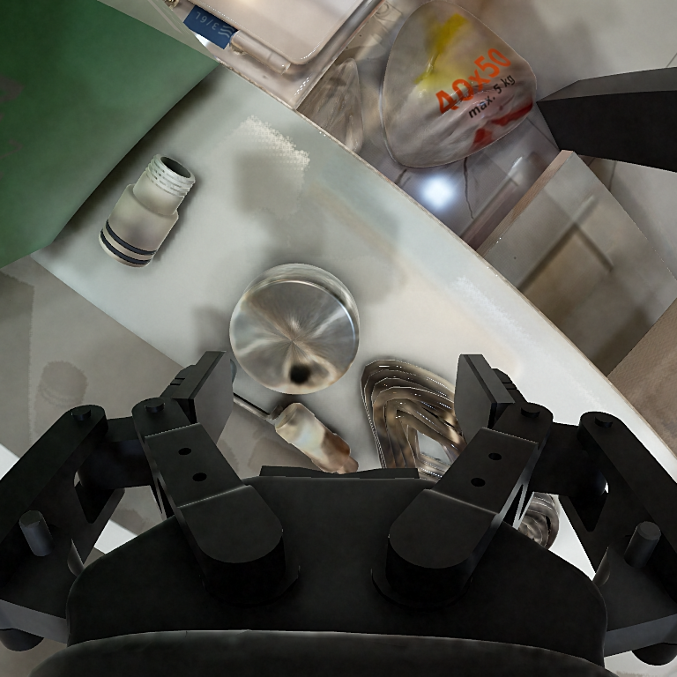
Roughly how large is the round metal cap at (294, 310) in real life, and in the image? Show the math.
Real span ≈ 5.7 cm
Edge pixels: (294, 263), (294, 394)
Span in pixels = 394 − 263 = 131 px
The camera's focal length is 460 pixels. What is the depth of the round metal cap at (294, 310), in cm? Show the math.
Depth = focal length × real span / span in pixels = 460 × 5.7 / 131 = 20.0 cm
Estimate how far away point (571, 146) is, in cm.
90.2
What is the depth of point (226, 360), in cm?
14.5
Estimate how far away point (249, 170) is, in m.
0.181
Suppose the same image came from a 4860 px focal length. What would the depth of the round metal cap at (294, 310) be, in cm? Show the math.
Depth = focal length × real span / span in pixels = 4860 × 5.7 / 131 = 211.5 cm
